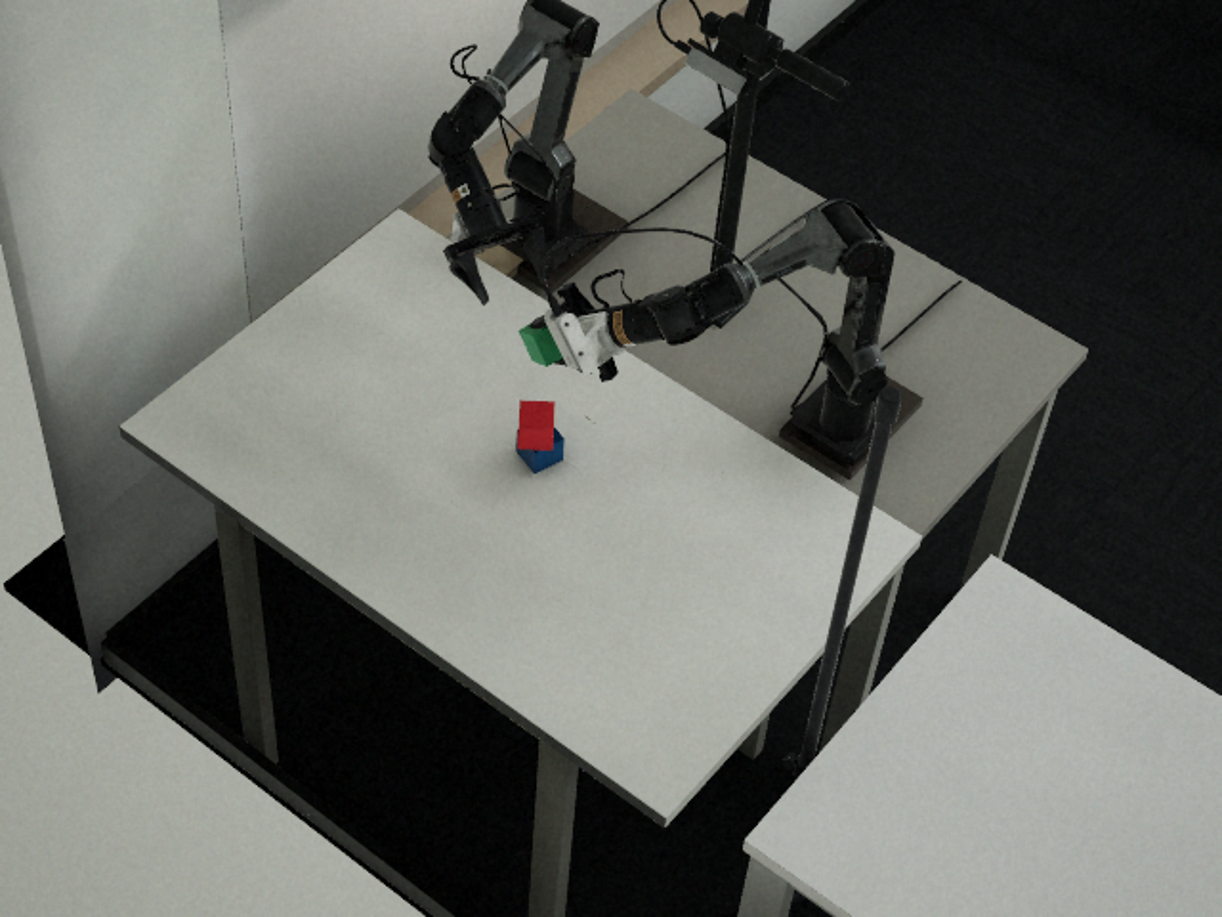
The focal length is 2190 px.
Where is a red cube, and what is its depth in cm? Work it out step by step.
Pixel: (539, 421)
Opposite edges: (535, 450), (537, 401)
Size in the image = √((537 - 535)² + (450 - 401)²) = 49 px
Physical size ≈ 7.1 cm
Depth = focal length × physical size / size in the image = 2190 × 7.1 / 49 = 317.3 cm
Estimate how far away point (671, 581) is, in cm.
305.4
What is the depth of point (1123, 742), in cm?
292.6
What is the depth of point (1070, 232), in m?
4.607
